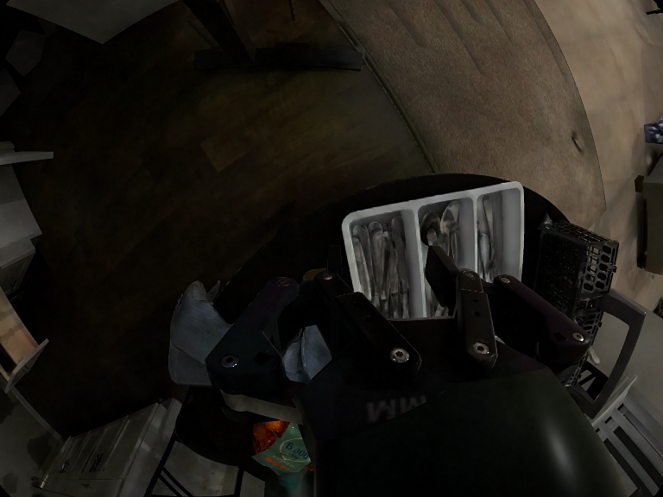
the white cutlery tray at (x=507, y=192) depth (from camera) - 386 millimeters
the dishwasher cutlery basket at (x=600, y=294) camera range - 322 millimeters
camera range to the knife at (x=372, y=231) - 396 millimeters
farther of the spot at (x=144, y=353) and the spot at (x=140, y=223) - The spot at (x=144, y=353)
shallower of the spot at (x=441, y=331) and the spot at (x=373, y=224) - The spot at (x=441, y=331)
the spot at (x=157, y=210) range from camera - 1062 millimeters
